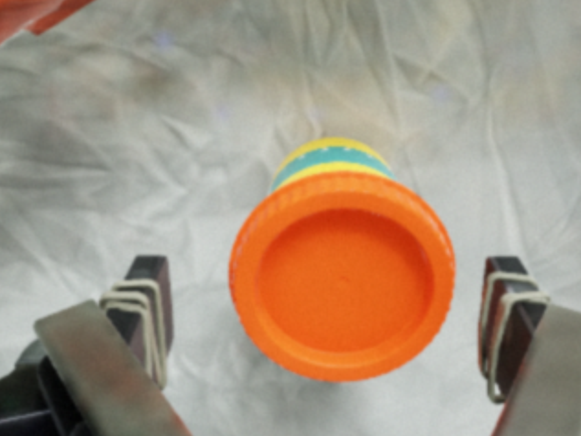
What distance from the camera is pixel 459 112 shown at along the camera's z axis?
199 millimetres

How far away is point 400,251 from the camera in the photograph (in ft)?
0.527

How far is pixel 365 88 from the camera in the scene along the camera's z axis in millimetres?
197

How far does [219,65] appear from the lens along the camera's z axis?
0.195m

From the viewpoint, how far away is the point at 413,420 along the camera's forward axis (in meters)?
0.242

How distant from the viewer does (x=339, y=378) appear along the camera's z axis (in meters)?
0.169

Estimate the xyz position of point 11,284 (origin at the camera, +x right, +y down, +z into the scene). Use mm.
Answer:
(-85, 20, 223)

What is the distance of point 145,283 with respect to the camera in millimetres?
145

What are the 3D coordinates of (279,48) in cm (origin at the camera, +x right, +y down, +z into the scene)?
(-0.3, -4.5, 19.3)

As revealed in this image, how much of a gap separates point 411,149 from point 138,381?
124 mm

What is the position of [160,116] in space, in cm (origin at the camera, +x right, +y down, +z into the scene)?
(-3.6, -2.8, 20.1)

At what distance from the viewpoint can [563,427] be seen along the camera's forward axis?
9.4cm

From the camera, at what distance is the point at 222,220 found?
213 mm

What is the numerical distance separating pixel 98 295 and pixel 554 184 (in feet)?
0.459

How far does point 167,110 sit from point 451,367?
120 mm
